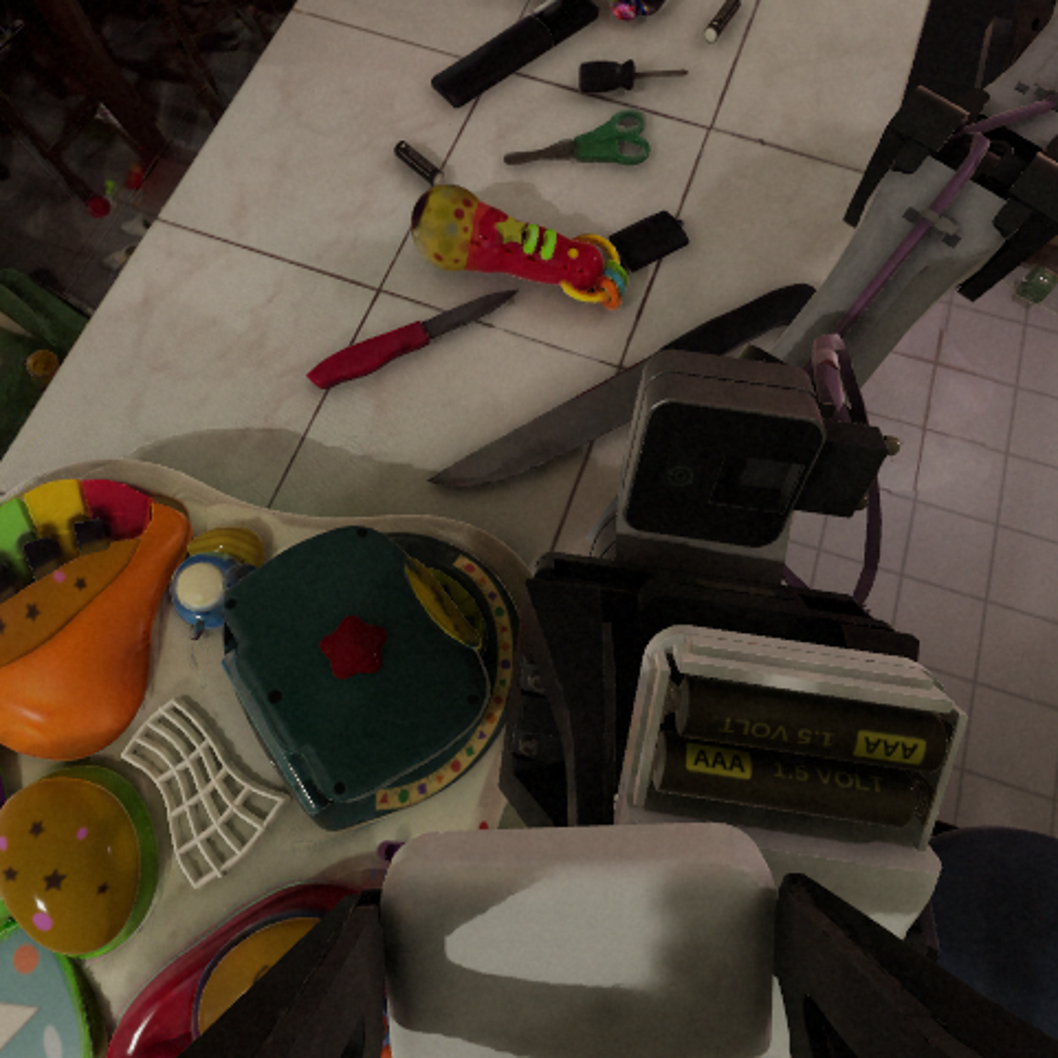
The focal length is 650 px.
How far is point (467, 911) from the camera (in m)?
0.084
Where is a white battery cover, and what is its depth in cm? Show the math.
Location: (575, 929)
Edges: (385, 966), (773, 953)
Size in pixels = √((773 - 385)² + (966 - 953)²) = 388 px
Actual size ≈ 5.1 cm
Distance from the camera = focal length × actual size / size in pixels = 650 × 5.1 / 388 = 8.5 cm
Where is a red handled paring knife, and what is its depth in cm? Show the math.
Location: (403, 337)
Edges: (309, 380), (507, 301)
Size in pixels = √((507 - 309)² + (380 - 301)²) = 213 px
Actual size ≈ 16.6 cm
Distance from the camera = focal length × actual size / size in pixels = 650 × 16.6 / 213 = 50.7 cm
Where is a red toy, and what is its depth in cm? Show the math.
Location: (577, 265)
Edges: (411, 214), (624, 289)
Size in pixels = √((624 - 411)² + (289 - 214)²) = 226 px
Actual size ≈ 17.0 cm
Distance from the camera = focal length × actual size / size in pixels = 650 × 17.0 / 226 = 48.9 cm
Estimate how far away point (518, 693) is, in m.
0.179
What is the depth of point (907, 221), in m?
0.303
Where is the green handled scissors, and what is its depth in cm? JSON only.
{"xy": [603, 150], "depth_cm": 56.1}
